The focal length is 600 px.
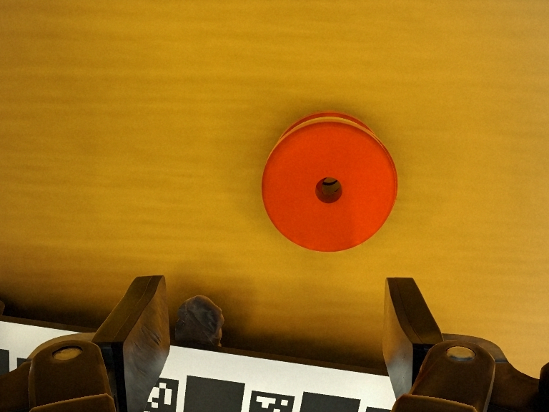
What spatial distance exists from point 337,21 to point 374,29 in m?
0.012

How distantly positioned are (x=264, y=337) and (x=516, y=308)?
93mm

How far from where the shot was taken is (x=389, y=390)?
0.203m

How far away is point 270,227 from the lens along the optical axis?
0.693 ft

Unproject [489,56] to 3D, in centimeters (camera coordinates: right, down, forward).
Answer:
(7.0, -4.8, 19.1)

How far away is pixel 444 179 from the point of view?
203mm

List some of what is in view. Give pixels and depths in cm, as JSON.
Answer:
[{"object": "orange disc", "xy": [298, 164], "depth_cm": 16.6}]

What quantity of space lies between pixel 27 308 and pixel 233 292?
7.6 centimetres

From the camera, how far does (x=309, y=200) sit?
0.552ft

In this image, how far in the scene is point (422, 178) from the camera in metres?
0.203

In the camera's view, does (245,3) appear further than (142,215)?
No

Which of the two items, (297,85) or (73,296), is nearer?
(297,85)

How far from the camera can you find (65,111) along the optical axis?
203 millimetres

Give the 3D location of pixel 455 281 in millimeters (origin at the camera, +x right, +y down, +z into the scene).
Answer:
(65, 27, 213)

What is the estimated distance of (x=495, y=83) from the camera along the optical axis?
19.3cm

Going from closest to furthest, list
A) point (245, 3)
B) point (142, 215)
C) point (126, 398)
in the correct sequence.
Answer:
point (126, 398)
point (245, 3)
point (142, 215)

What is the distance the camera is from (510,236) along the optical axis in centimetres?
20.8

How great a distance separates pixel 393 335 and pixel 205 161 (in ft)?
0.325
